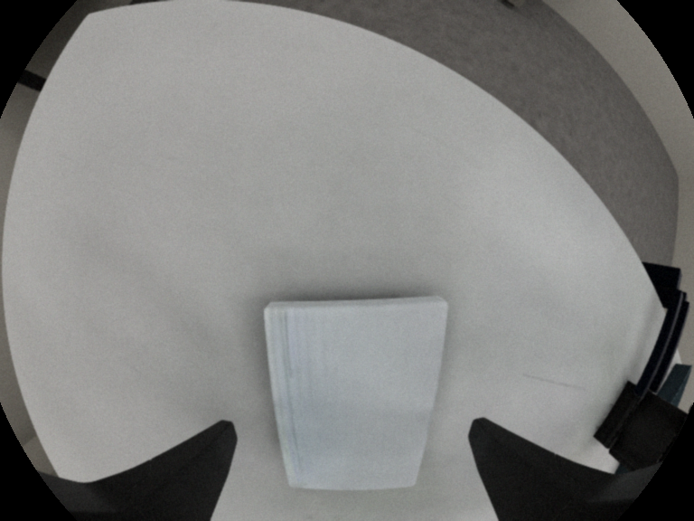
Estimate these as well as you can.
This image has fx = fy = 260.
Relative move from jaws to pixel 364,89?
Right 0.5 cm; up 12.9 cm; forward 2.7 cm.
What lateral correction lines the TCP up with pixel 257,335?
Left 3.8 cm.
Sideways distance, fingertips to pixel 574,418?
Right 16.9 cm.
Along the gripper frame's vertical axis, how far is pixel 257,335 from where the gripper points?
Up 3.0 cm.
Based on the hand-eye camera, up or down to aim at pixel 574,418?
Down.
